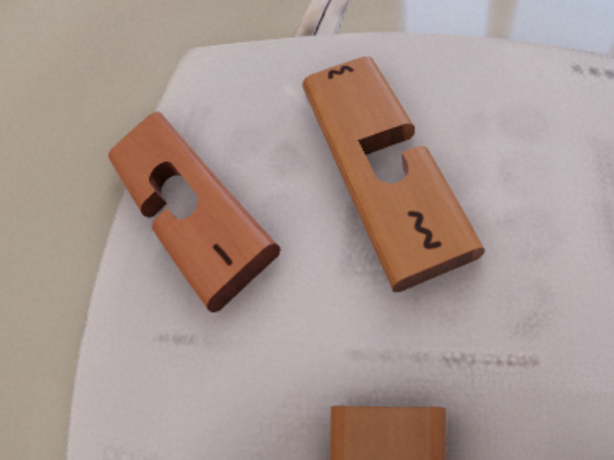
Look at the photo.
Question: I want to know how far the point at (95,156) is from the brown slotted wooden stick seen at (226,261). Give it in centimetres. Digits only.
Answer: 10.8

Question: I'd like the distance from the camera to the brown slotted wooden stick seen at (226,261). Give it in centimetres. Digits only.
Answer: 13.0

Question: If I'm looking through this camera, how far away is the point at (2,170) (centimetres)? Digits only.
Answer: 21.6

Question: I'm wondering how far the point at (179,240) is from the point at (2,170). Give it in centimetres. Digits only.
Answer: 16.6

